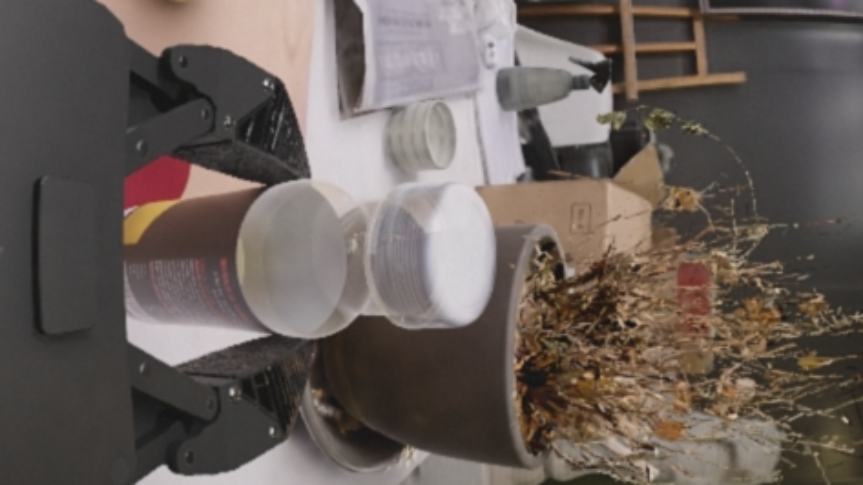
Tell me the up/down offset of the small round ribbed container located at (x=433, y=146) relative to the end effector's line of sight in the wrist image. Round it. The gripper's vertical error to the small round ribbed container located at (x=433, y=146), expressed in its own frame, is 13 cm up.
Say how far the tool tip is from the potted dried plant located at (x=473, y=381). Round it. The potted dried plant located at (x=473, y=381) is located 21 cm from the end effector's fingertips.
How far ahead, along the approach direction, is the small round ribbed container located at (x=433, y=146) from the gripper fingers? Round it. For the fingertips to be even with the small round ribbed container located at (x=433, y=146), the arm must advance 40 cm.
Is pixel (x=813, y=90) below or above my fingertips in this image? Pixel (x=813, y=90) appears above the fingertips in the image.
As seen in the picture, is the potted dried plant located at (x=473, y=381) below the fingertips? Yes.
